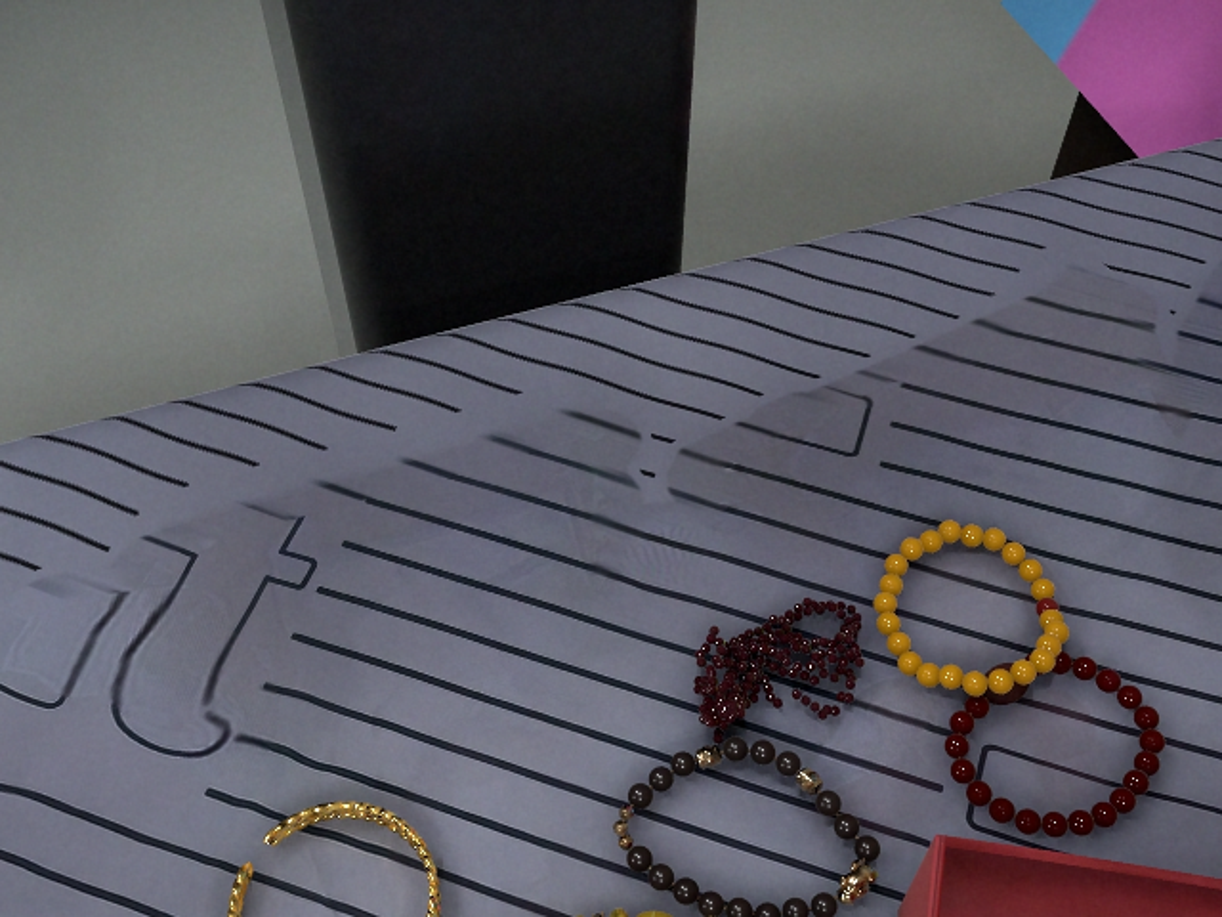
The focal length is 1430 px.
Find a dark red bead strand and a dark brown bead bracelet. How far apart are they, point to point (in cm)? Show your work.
Dark red bead strand: at (707, 686), depth ~ 43.7 cm
Dark brown bead bracelet: at (804, 778), depth ~ 41.9 cm
Gap in the image plane ~ 3.6 cm
Depth gap = 43.7 - 41.9 = 1.8 cm
Total distance = sqrt(gap in the image plane**2 + depth gap**2) = sqrt(3.6**2 + 1.8**2) = 4.0 cm
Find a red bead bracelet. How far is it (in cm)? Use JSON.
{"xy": [1079, 824], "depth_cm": 41.8}
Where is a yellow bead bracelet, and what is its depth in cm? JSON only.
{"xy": [1022, 675], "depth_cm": 43.5}
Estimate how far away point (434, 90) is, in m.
0.54
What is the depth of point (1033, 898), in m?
0.38
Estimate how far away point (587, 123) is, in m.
0.58
